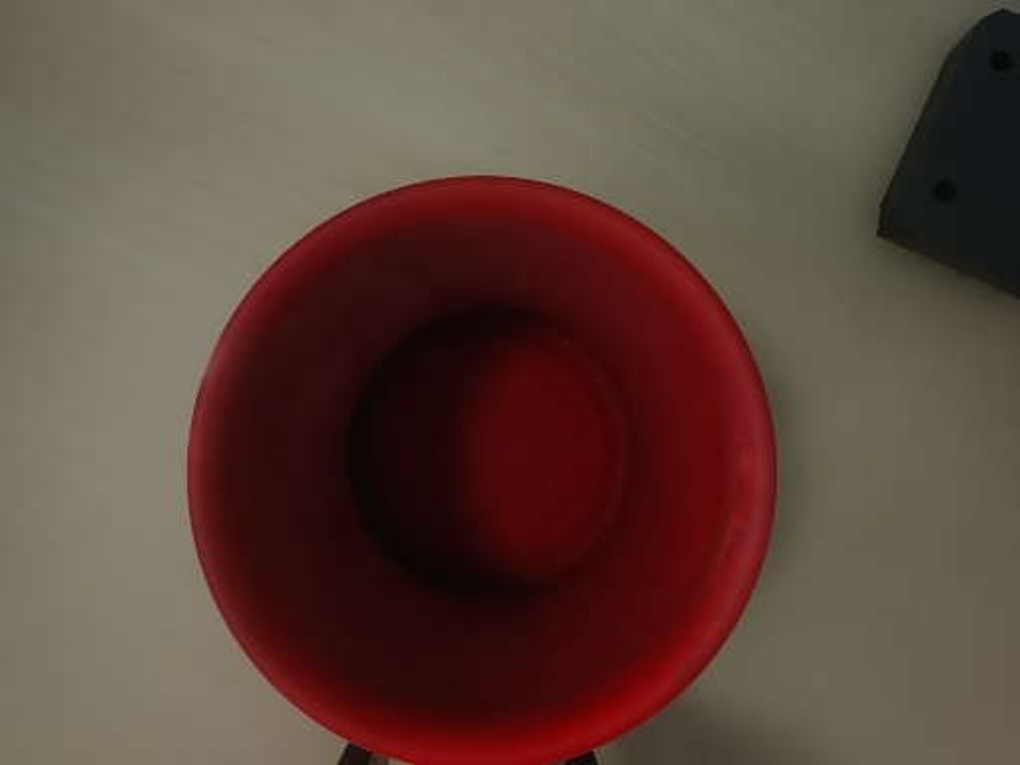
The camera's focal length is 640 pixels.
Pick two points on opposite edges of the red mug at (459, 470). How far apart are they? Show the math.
Actual size ≈ 8.7 cm
Endpoints: (187, 470), (776, 470)
Size in pixels = 776 − 187 = 589 px
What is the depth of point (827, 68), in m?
0.182
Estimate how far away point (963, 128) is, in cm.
16.9
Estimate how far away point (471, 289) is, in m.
0.151
